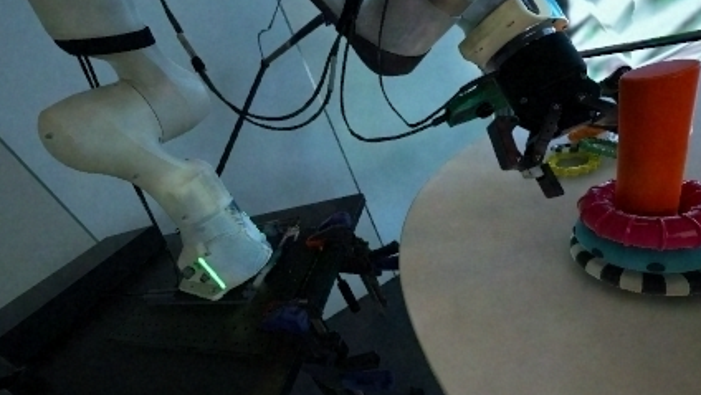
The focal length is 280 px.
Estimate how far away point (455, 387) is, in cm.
25.7
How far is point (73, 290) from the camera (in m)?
0.80
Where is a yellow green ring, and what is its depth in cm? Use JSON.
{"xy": [549, 161], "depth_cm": 46.3}
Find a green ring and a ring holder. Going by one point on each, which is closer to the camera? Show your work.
Green ring: at (587, 141), depth: about 43.9 cm
Ring holder: at (647, 108), depth: about 20.9 cm
Depths: 20.9 < 43.9
Answer: ring holder
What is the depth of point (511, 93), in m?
0.32
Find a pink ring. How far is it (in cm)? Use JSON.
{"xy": [596, 212], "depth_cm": 26.3}
